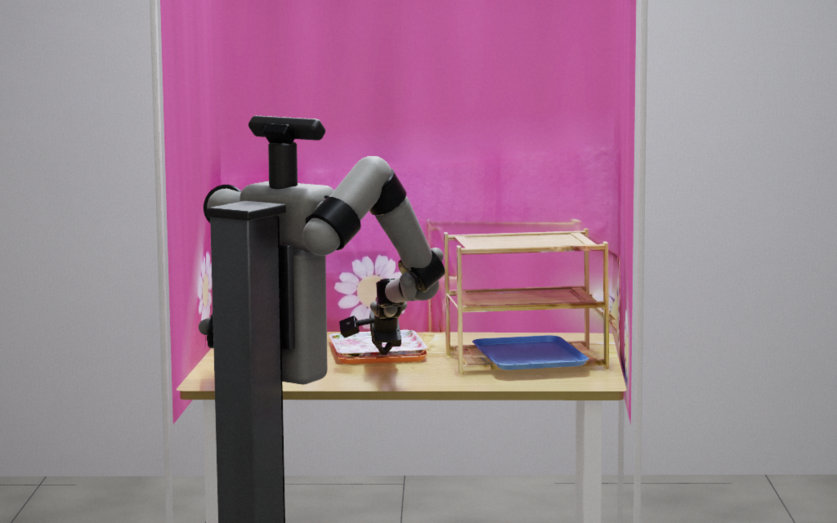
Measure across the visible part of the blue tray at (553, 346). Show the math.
Real size ≈ 23.4 cm
Edge pixels: (484, 354), (578, 350)
Apparent size = √((578 - 484)² + (354 - 350)²) = 94 px
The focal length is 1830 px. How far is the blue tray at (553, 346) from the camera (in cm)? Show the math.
Distance = focal length · real size / apparent size = 1830 · 23.4 / 94 = 455.6 cm
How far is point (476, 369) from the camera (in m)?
4.319
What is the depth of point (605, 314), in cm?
434.4
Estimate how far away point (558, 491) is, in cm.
590.9
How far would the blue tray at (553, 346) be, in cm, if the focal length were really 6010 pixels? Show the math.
Distance = focal length · real size / apparent size = 6010 · 23.4 / 94 = 1496.1 cm
